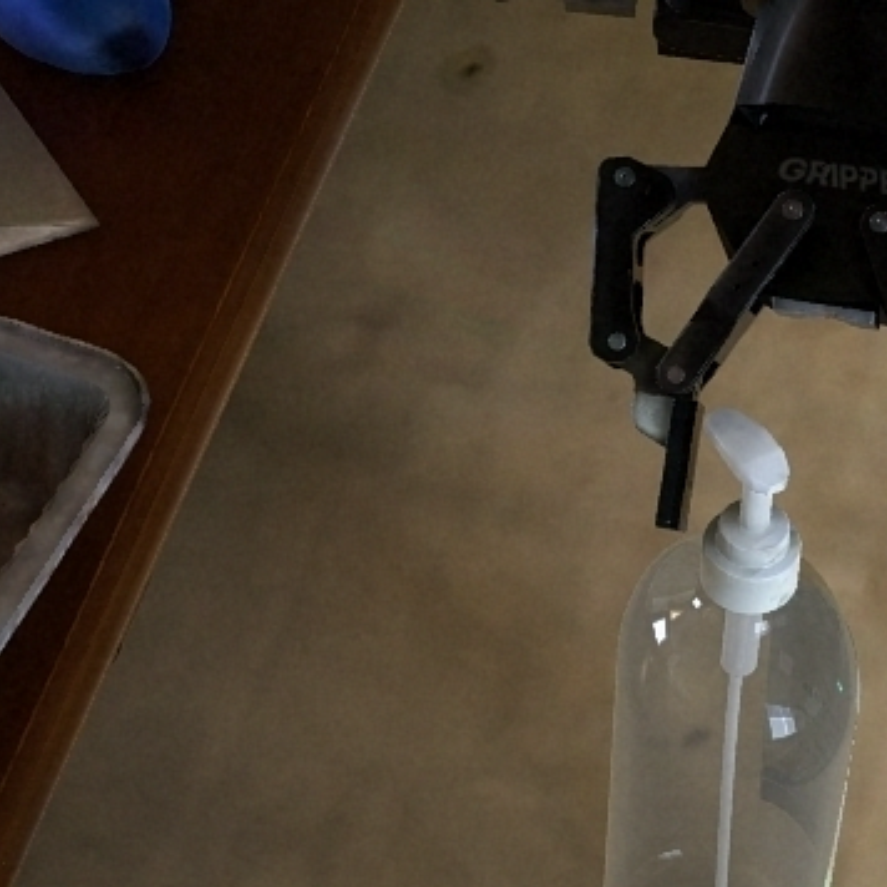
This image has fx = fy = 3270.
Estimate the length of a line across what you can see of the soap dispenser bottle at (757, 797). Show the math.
True size ≈ 7.7 cm
Endpoints: (610, 789), (844, 803)
Size in pixels = sqrt((844 - 610)^2 + (803 - 789)^2) = 234 px
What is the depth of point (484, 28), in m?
1.411
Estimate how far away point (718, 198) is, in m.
0.938
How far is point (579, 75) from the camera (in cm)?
139.6
